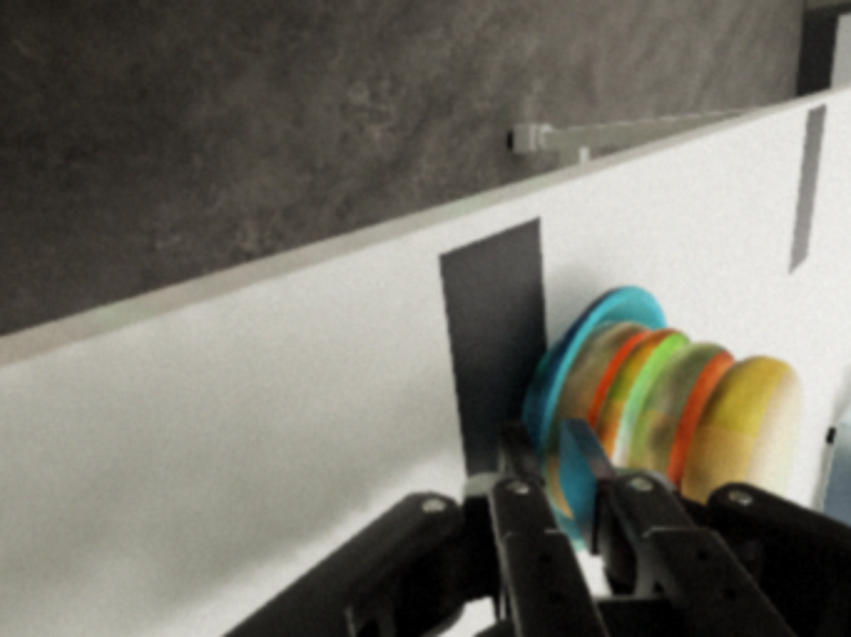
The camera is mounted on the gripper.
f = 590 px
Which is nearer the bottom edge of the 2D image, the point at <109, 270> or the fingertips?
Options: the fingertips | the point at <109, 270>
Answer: the fingertips
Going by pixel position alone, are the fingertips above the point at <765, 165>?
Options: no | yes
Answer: no
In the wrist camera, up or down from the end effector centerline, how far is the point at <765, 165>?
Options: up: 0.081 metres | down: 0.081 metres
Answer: up: 0.081 metres
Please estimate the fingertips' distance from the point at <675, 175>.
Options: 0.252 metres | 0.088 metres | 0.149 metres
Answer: 0.149 metres
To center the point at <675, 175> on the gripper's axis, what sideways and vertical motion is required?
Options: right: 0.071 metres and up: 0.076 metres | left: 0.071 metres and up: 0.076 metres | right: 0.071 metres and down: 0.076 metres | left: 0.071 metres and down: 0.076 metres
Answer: right: 0.071 metres and up: 0.076 metres
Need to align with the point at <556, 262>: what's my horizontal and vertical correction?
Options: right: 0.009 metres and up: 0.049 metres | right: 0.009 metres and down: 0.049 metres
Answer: right: 0.009 metres and up: 0.049 metres
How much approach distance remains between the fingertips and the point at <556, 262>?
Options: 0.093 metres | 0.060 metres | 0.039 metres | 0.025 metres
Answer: 0.039 metres
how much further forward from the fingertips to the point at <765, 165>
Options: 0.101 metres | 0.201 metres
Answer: 0.201 metres
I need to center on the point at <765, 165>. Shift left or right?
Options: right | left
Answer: right
